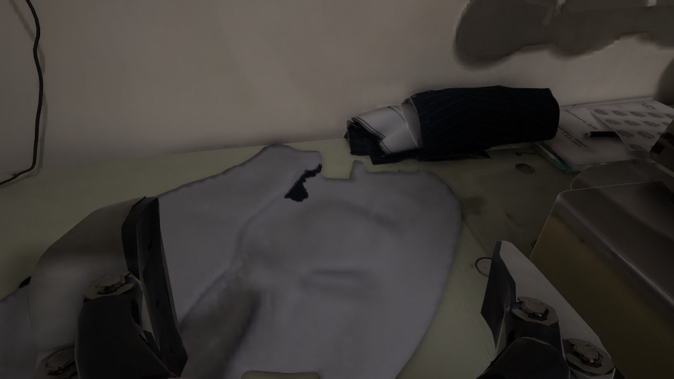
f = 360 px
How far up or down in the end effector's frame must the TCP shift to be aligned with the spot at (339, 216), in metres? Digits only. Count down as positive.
+0.126

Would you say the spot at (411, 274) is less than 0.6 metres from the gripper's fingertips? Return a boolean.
true

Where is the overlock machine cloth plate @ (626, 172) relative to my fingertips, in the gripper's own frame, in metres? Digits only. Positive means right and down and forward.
[+0.279, +0.052, +0.209]

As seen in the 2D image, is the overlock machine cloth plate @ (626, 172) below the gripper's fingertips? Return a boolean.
false

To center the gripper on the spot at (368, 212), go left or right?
right

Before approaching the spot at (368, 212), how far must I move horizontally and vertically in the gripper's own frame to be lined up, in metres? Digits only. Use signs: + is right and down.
[+0.040, +0.126]

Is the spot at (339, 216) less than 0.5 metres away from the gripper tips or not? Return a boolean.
true

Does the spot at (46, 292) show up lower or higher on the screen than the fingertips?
lower

